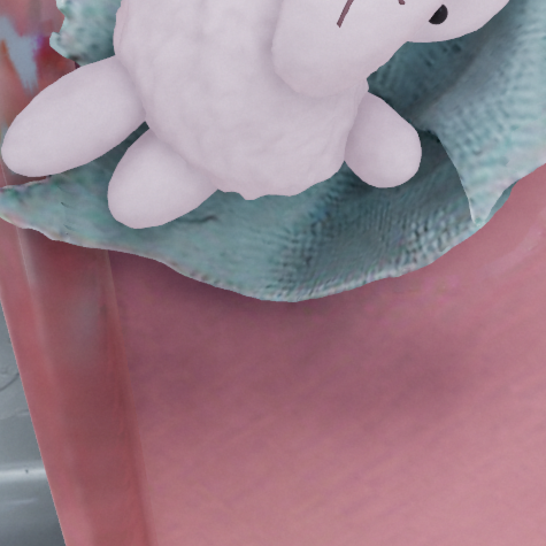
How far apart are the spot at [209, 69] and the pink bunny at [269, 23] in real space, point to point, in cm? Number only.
1.0
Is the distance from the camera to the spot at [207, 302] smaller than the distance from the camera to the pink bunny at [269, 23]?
No
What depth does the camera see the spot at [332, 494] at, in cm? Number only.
18.2
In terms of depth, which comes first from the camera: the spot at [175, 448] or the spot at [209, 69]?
spot at [209, 69]
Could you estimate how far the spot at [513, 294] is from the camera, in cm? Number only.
15.9
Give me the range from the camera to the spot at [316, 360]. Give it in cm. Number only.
16.4
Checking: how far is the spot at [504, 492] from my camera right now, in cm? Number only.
18.5
